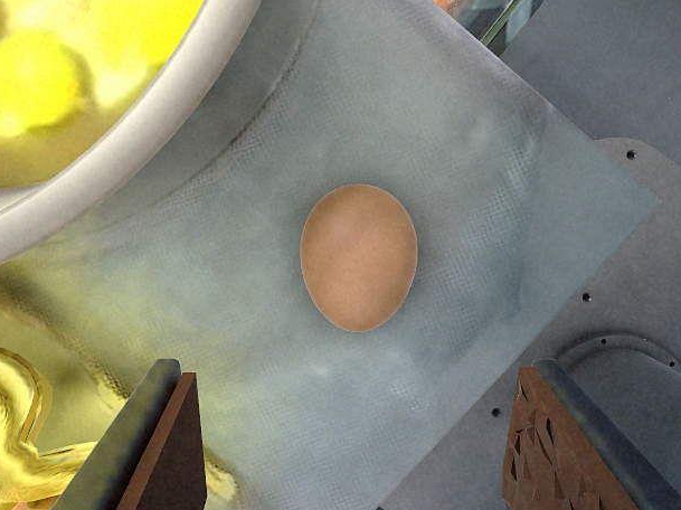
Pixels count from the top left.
The straight-line distance between the surface at <259, 418> and the light brown egg at <362, 232> is 10.0 centimetres.
distance from the surface at <525, 275> to the surface at <11, 167> is roughly 19.9 centimetres
The direct distance between the surface at <488, 101> and the surface at <221, 433> works out to 17.3 centimetres.
The Euclidean distance from the surface at <653, 412> to the surface at <66, 472> measures 50.9 centimetres.
The estimated depth of the light brown egg at <362, 232> from the camera is 15.3 centimetres.
